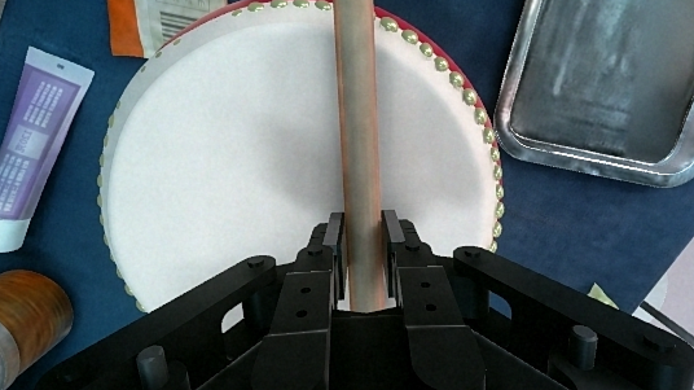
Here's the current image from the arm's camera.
To bring the tool in line with the brown round jar located at [35, 297], nudge it left.
The z-distance from the camera to the brown round jar located at [35, 297] is 286 mm.
On the wrist cam picture, the brown round jar located at [35, 297] is away from where the fingers aim, vertically, by 104 mm down.
